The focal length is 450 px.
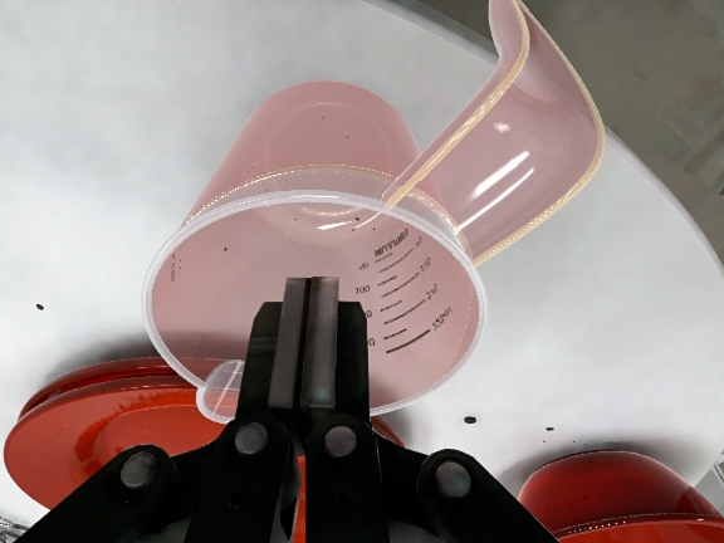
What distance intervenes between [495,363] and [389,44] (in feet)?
0.620

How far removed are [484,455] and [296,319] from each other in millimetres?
303

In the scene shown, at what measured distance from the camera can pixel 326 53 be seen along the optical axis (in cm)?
14.5

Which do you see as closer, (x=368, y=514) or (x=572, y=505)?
(x=368, y=514)

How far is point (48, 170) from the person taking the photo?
0.559 feet

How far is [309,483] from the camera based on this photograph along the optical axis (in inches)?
2.78

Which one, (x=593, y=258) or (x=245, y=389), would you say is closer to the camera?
(x=245, y=389)

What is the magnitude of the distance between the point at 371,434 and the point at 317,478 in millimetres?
12

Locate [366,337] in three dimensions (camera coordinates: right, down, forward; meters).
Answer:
(0.001, 0.014, 0.098)

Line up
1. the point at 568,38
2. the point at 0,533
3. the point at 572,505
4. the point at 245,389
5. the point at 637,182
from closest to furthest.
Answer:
the point at 245,389 → the point at 637,182 → the point at 572,505 → the point at 0,533 → the point at 568,38

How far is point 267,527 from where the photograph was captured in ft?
0.216

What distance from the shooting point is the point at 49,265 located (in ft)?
0.668

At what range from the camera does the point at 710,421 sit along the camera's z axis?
1.039 feet

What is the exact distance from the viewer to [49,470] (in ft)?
0.921

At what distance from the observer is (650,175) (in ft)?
0.590

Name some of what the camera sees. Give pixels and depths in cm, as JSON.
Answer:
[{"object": "translucent pink plastic cup", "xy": [208, 278], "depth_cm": 13.8}]

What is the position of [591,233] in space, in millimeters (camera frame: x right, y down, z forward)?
(101, -17, 199)

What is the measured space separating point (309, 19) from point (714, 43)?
103.5 cm
